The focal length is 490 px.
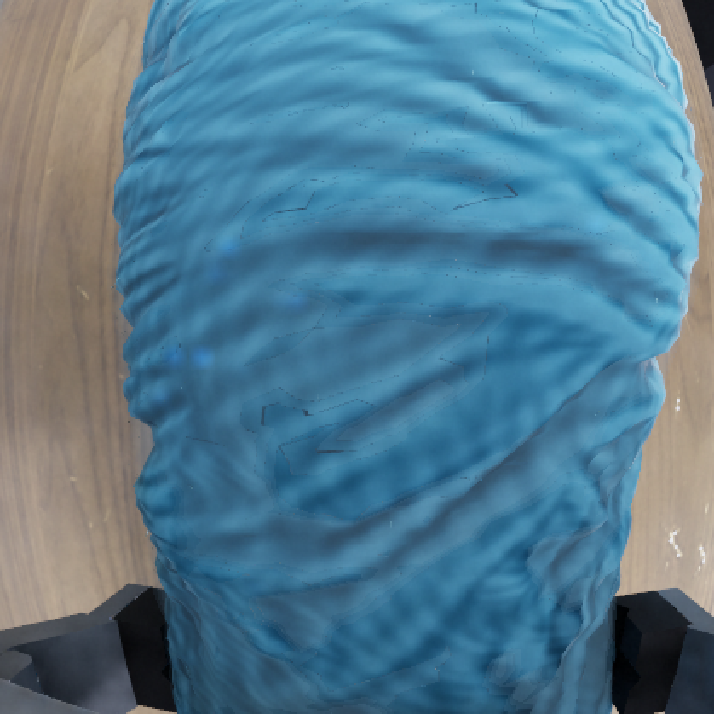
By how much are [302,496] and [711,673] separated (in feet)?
0.222

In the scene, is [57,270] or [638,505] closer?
[57,270]

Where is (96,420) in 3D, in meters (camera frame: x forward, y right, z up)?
(0.197, -0.116, -0.026)

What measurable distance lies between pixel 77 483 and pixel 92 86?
7.60 inches

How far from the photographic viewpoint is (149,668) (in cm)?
6.5

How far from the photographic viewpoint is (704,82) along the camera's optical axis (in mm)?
245

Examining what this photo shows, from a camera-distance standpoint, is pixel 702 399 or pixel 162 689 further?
pixel 702 399

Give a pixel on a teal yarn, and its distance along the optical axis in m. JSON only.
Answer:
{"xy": [357, 36], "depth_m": 0.040}

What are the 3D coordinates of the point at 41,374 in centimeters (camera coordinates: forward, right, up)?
(19.4, -14.4, -0.5)

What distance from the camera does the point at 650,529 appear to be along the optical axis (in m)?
0.227

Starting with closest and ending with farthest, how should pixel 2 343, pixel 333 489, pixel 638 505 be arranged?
1. pixel 333 489
2. pixel 2 343
3. pixel 638 505

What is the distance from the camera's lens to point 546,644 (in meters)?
0.051

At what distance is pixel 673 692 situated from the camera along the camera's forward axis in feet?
0.179

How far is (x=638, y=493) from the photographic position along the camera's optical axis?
0.741 ft

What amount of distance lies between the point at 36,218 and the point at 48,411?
0.091 meters

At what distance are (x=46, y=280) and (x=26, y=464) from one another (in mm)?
85

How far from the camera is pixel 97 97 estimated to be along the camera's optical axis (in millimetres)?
201

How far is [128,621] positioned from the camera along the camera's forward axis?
2.58 inches
